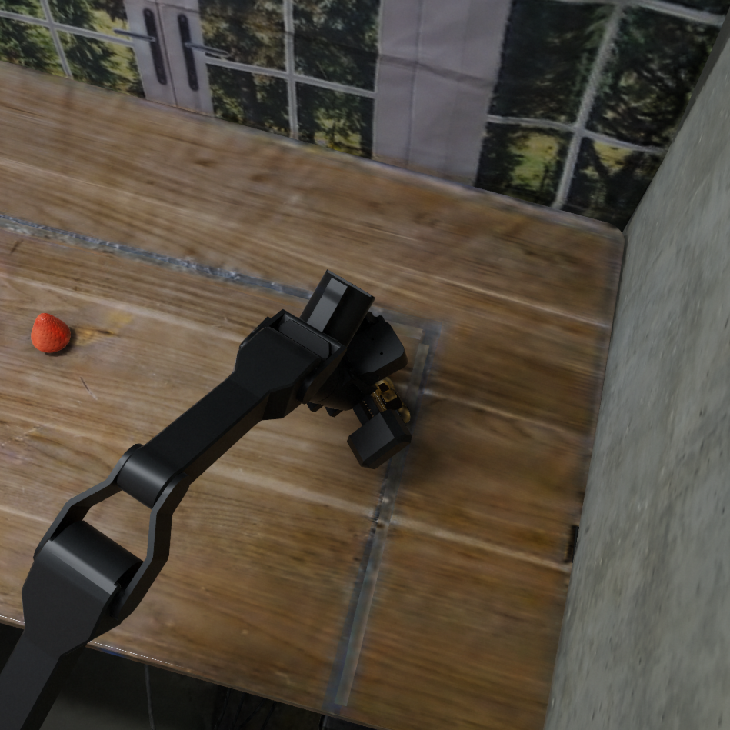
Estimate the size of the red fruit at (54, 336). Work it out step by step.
Actual size ≈ 4.4 cm
Edges: (33, 327), (69, 342)
Apparent size = sqrt((69 - 33)^2 + (342 - 327)^2) = 39 px
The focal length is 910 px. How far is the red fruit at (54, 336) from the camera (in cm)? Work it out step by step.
Depth = focal length * actual size / apparent size = 910 * 4.4 / 39 = 102.7 cm
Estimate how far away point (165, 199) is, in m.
1.222
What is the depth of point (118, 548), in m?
0.696
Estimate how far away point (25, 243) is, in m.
1.162
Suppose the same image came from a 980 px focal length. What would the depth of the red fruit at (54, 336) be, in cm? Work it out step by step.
Depth = focal length * actual size / apparent size = 980 * 4.4 / 39 = 110.6 cm
